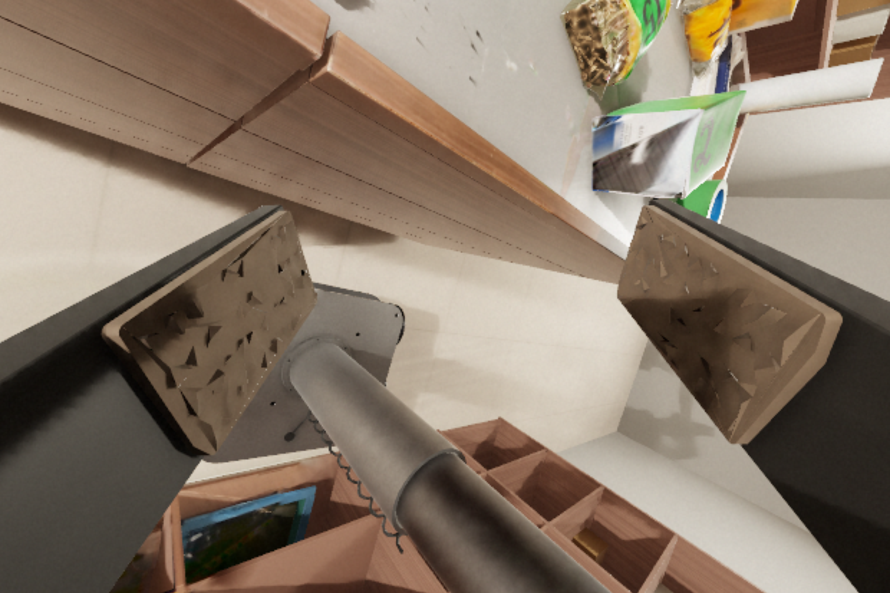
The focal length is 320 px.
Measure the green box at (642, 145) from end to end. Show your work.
Actual size ≈ 15.5 cm
Edge pixels: (591, 145), (730, 145)
Apparent size = 730 − 591 = 139 px
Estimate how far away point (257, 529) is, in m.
1.156
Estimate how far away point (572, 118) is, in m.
0.313
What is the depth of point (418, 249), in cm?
142.0
